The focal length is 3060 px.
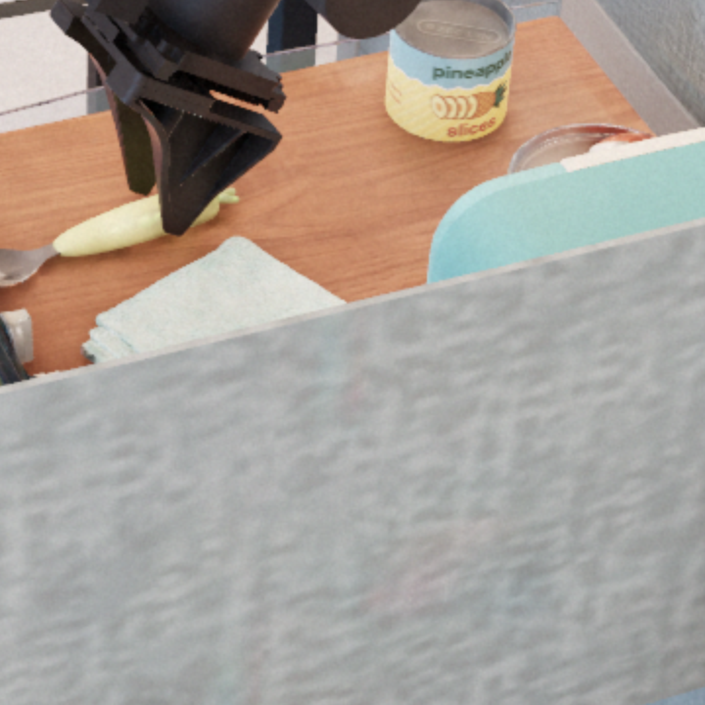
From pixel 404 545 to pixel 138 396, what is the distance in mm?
176

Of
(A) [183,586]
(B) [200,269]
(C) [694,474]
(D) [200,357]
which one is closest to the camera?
(D) [200,357]

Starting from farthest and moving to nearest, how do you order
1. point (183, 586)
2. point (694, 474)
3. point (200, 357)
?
point (694, 474) → point (183, 586) → point (200, 357)

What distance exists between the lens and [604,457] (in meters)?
1.34

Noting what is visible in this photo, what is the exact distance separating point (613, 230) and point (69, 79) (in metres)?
1.58

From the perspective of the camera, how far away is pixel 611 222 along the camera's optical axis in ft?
4.41

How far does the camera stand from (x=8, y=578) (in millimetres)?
1232

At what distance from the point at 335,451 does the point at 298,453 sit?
0.69 inches

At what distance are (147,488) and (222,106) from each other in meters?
0.31

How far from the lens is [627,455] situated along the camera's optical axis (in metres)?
1.34

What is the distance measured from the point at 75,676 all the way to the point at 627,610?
10.89 inches

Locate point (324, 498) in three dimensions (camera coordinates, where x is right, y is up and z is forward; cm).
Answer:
(-1.2, -6.1, 128.0)

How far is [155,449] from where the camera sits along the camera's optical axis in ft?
4.00

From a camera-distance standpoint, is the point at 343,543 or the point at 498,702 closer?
the point at 343,543

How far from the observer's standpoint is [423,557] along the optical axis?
1331mm

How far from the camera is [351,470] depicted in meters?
1.28

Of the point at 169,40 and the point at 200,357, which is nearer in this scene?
the point at 200,357

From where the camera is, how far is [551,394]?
4.256ft

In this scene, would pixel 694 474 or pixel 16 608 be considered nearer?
pixel 16 608

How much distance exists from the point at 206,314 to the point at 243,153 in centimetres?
8.5

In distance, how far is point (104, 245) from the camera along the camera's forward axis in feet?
5.05

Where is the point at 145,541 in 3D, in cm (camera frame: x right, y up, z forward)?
(-8.5, -7.7, 125.1)

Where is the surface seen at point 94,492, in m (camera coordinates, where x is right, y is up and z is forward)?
(-0.103, -0.056, 1.221)
